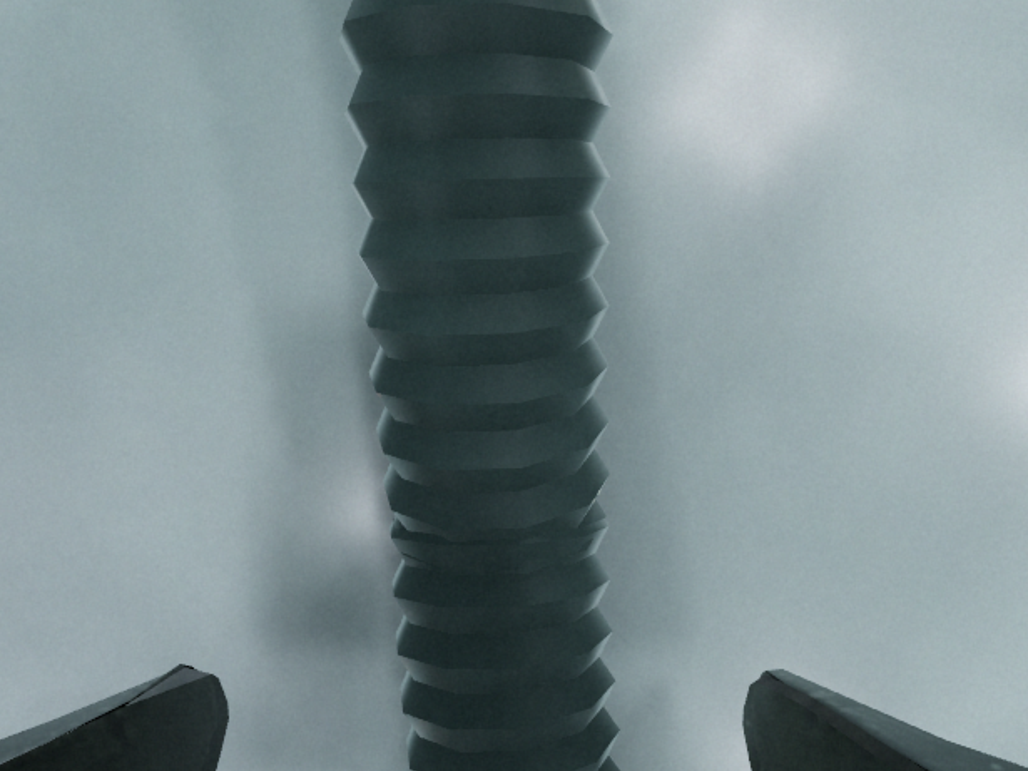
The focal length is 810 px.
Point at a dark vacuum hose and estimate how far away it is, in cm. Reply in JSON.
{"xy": [468, 188], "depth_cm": 9.9}
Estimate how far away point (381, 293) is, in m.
0.112
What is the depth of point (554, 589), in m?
0.121
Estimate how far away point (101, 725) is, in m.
0.087
